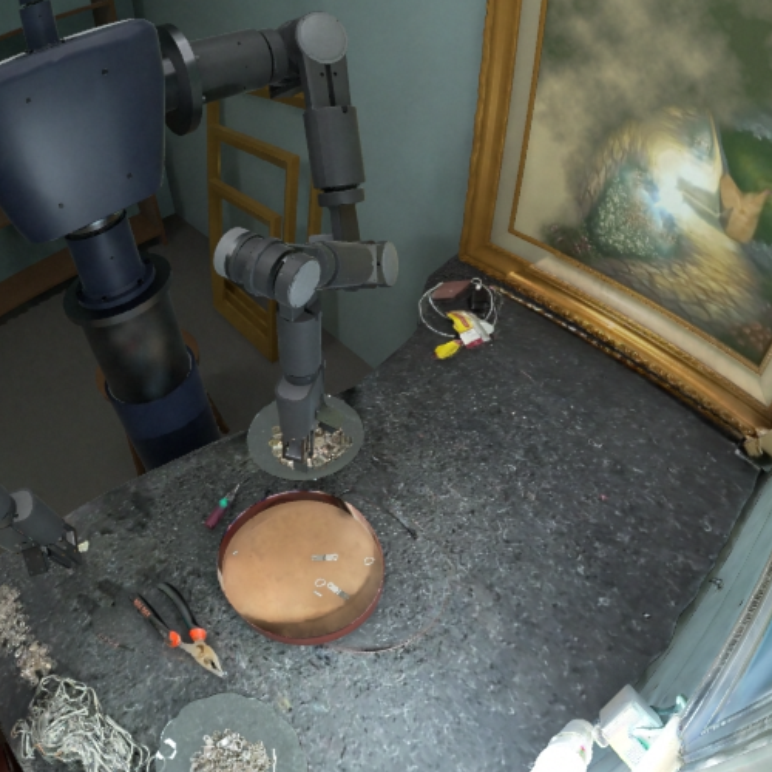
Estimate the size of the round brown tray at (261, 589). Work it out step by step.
Physical span ≈ 22.3 cm
Edges: (230, 604), (373, 532)
Span in pixels = √((373 − 230)² + (604 − 532)²) = 160 px
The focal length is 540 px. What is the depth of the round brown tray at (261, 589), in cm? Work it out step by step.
Depth = focal length × physical span / span in pixels = 540 × 22.3 / 160 = 75.3 cm
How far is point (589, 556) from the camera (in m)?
0.720
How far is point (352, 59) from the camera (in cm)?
120.6
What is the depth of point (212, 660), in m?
0.625
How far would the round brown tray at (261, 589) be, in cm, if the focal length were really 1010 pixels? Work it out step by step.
Depth = focal length × physical span / span in pixels = 1010 × 22.3 / 160 = 140.8 cm
